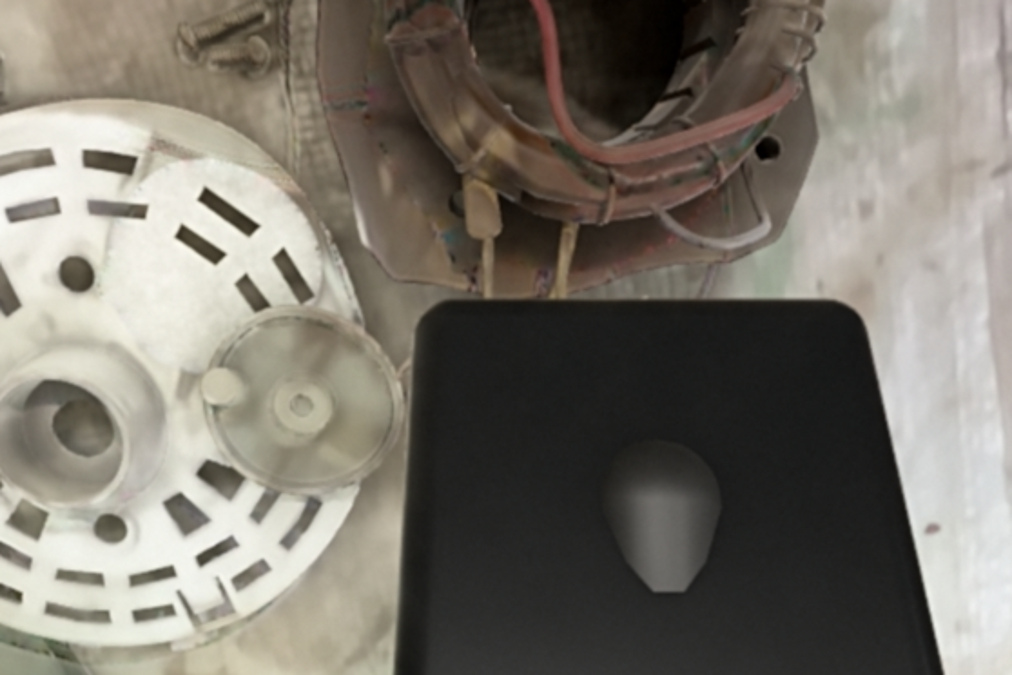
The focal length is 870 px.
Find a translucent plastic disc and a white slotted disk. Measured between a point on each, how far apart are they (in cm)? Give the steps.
Translucent plastic disc: pixel (271, 427), depth ≈ 19.8 cm
White slotted disk: pixel (147, 307), depth ≈ 19.3 cm
Difference in the image plane ≈ 3.7 cm
Depth difference = 19.8 - 19.3 = 0.5 cm
Distance = sqrt(difference in the image plane^2 + depth difference^2) = sqrt(3.7^2 + 0.5^2) = 3.7 cm
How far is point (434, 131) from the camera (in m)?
0.14
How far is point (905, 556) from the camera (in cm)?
6.7
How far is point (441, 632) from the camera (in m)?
0.06
